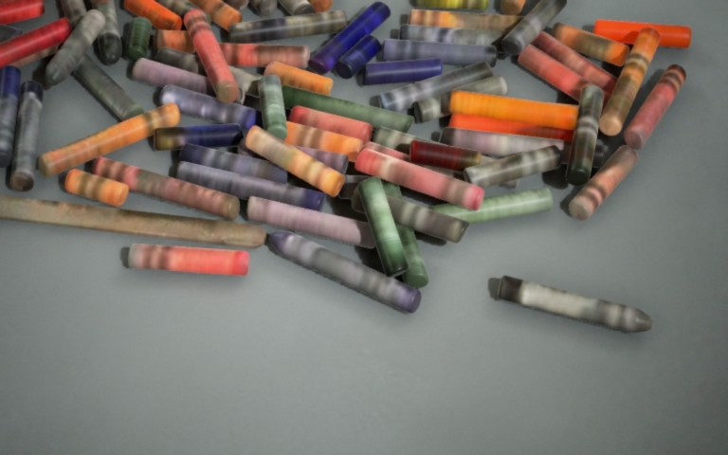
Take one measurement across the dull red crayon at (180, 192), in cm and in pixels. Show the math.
Actual size ≈ 5.4 cm
Edges: (92, 166), (239, 210)
Size in pixels = √((239 − 92)² + (210 − 166)²) = 153 px
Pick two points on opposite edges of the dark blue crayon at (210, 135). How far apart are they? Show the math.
Actual size ≈ 3.1 cm
Edges: (153, 139), (243, 134)
Size in pixels = √((243 − 153)² + (139 − 134)²) = 90 px
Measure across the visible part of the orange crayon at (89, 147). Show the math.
Actual size ≈ 5.3 cm
Edges: (38, 168), (179, 111)
Size in pixels = √((179 − 38)² + (168 − 111)²) = 152 px
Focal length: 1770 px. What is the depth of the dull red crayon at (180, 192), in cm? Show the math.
Distance from the camera = focal length × actual size / size in pixels = 1770 × 5.4 / 153 = 62.5 cm
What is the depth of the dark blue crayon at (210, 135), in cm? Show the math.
Distance from the camera = focal length × actual size / size in pixels = 1770 × 3.1 / 90 = 61.0 cm
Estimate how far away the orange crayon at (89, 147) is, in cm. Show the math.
Distance from the camera = focal length × actual size / size in pixels = 1770 × 5.3 / 152 = 61.7 cm
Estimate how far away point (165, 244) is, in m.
0.59
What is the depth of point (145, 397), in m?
0.55
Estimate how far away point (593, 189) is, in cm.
60.6
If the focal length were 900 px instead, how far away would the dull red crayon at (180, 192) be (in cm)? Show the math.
Distance from the camera = focal length × actual size / size in pixels = 900 × 5.4 / 153 = 31.8 cm
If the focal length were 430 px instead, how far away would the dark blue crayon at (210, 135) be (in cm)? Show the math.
Distance from the camera = focal length × actual size / size in pixels = 430 × 3.1 / 90 = 14.8 cm
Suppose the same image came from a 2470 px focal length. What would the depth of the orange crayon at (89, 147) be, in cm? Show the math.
Distance from the camera = focal length × actual size / size in pixels = 2470 × 5.3 / 152 = 86.1 cm
